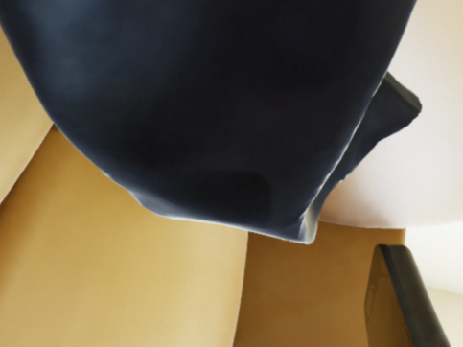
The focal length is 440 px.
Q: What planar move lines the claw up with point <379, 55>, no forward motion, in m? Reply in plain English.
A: Needs 0.046 m right and 0.040 m up to point at point <379, 55>.
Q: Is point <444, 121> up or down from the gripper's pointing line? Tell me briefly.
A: You'd move down.
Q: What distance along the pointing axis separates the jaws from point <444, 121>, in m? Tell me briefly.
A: It's 0.357 m.
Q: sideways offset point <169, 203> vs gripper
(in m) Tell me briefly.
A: Something like 0.006 m left.
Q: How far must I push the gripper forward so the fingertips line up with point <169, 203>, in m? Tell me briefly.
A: Estimated 0.015 m.
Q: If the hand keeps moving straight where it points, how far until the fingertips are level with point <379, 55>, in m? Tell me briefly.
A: 0.018 m in the pointing direction.
